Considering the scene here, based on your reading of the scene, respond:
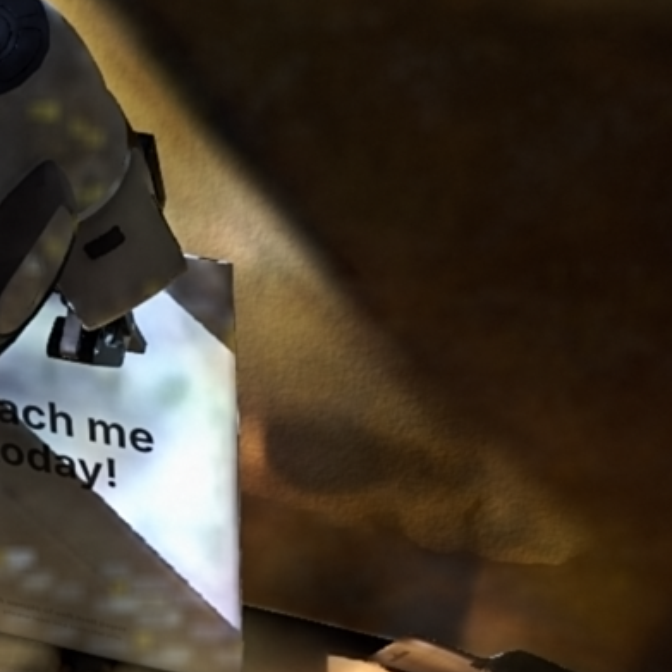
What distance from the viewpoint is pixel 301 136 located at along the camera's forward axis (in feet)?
6.65

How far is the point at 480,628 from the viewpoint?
7.027 feet

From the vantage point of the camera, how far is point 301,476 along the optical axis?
2.11 metres

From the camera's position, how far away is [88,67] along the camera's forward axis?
5.709 ft

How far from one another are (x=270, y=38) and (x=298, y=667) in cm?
40.2

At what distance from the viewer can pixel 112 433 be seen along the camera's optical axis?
6.802 ft

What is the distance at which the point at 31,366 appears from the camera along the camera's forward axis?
2065mm

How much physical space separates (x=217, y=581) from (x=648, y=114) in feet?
1.26

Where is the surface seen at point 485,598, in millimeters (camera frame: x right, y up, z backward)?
(90, -158, -2128)

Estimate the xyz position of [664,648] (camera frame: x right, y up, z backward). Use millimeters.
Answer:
(196, -187, -2123)

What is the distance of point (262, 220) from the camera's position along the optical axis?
6.706 feet

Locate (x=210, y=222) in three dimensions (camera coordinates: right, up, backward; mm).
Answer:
(-72, 65, -2050)

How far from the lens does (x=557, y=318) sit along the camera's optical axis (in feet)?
6.68

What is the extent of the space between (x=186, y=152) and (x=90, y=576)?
0.911ft

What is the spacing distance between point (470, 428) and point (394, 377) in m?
0.05

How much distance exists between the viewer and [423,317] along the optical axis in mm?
2046

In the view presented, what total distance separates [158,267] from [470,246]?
274 mm
